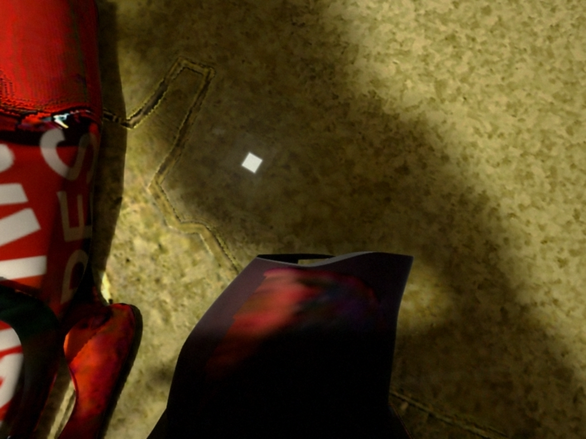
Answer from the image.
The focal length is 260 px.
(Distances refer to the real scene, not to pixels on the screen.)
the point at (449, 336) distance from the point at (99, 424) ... 20.6 cm.
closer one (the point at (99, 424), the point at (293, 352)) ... The point at (293, 352).
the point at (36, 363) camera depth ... 12.3 cm.
